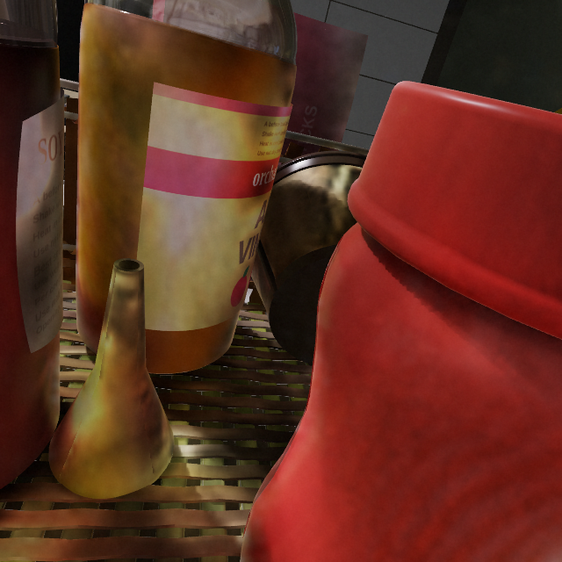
### How far off is the yellowish container seen at column 123, row 410 from whoever took this picture? Roughly is fine.
12 cm

### Looking at this photo, what's the depth of point column 311, row 346? Roughly is fine.
19 cm

### Depth to point column 61, row 467, please. Roughly is fine.
13 cm

### what depth is point column 464, row 486 at
Roughly is fine.
6 cm

### is point column 212, row 311 further away than 11 cm from cam
yep

### How much distance lies between point column 137, row 333 and the yellowish container seen at column 123, row 410, point to point? Roughly is fine.
2 cm

### Say the depth of point column 137, row 333. Roughly is fine.
12 cm

### So how far is point column 464, row 486 from point column 61, row 467? Roughly is fine.
11 cm

